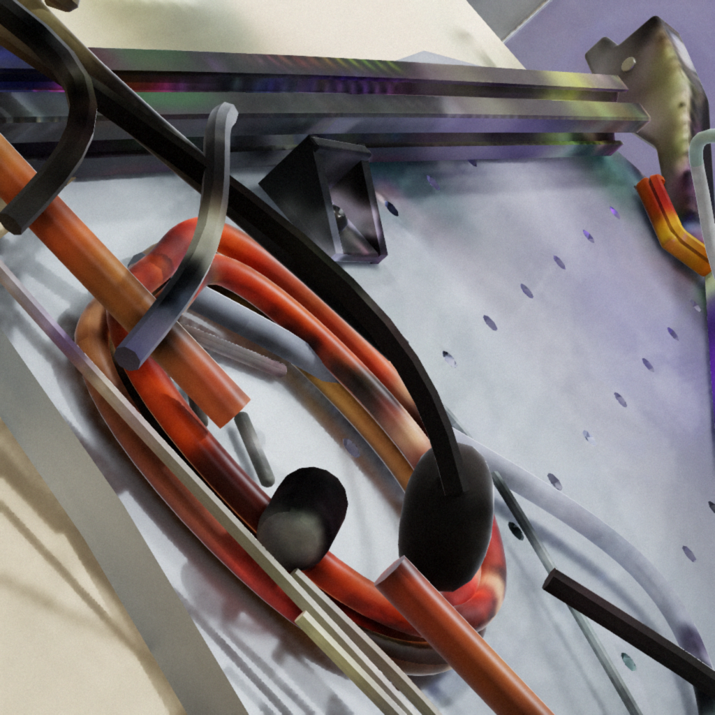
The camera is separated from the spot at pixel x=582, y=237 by 73.5 cm.
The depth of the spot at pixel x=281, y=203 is 57.4 cm.
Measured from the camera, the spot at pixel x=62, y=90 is 49.1 cm away.
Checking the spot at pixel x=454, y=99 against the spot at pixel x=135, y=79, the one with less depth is the spot at pixel x=135, y=79.
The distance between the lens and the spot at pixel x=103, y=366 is 44.5 cm.
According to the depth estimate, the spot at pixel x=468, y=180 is 69.1 cm from the camera.
